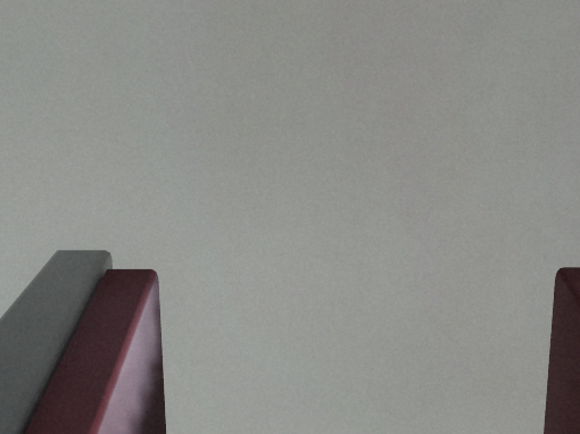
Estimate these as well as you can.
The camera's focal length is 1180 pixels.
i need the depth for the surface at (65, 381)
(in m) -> about 0.055 meters
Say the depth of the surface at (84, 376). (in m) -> about 0.056 meters
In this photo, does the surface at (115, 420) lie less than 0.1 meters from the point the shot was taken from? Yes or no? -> yes
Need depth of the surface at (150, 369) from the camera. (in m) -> about 0.068 meters
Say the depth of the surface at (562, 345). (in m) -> about 0.069 meters
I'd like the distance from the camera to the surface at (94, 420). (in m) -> about 0.051 meters
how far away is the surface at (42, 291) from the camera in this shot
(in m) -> about 0.065 meters
